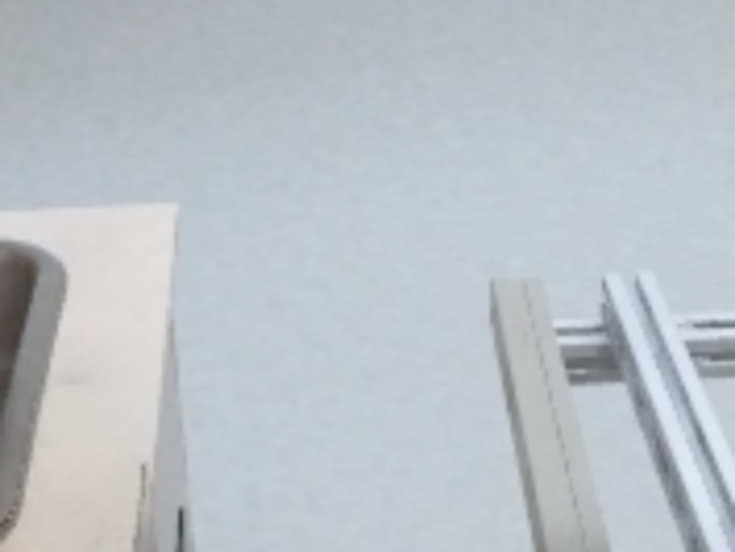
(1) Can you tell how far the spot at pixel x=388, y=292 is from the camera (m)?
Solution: 1.98
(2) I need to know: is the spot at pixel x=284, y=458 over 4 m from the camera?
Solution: No
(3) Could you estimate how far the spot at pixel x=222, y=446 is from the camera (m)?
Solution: 1.70
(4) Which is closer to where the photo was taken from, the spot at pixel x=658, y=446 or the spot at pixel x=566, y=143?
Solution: spot at pixel x=658, y=446
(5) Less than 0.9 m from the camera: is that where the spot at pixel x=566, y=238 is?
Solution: No
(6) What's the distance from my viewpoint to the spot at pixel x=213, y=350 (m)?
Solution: 1.87
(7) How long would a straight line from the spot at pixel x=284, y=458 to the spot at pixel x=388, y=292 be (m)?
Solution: 0.37
